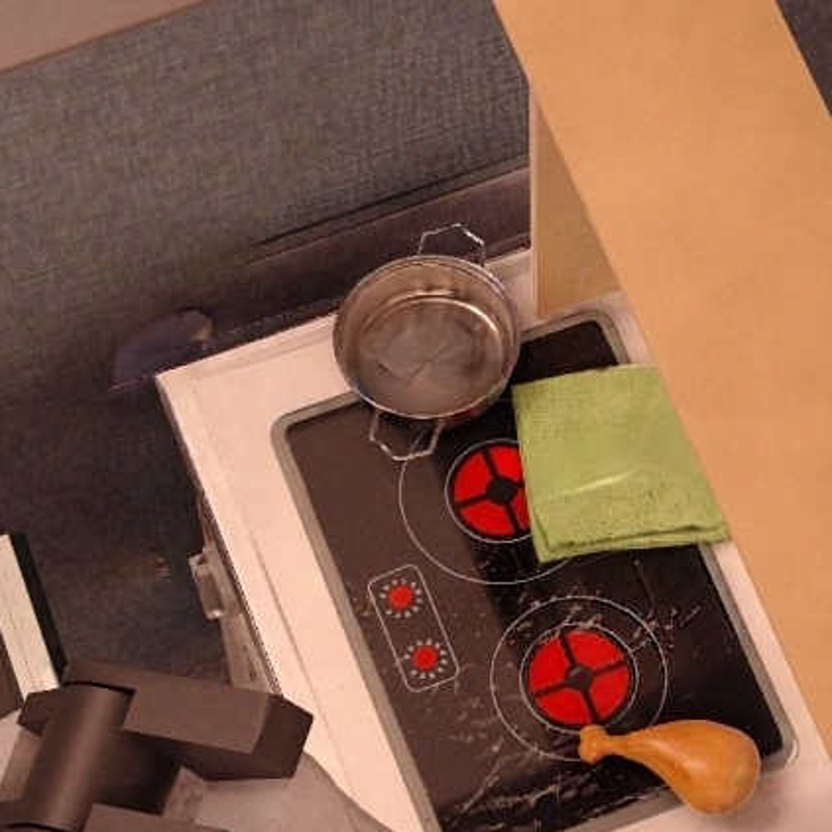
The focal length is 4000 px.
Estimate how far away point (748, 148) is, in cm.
172.0
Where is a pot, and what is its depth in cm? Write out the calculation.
Position in the image: (455, 358)
Opposite edges: (356, 396), (505, 285)
Apparent size = √((505 − 356)² + (396 − 285)²) = 186 px
Actual size ≈ 10.3 cm
Distance = focal length × actual size ÷ apparent size = 4000 × 10.3 ÷ 186 = 221.5 cm
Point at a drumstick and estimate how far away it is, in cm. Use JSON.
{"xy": [675, 756], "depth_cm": 203.2}
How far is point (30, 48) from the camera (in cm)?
199.3
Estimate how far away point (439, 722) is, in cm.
208.0
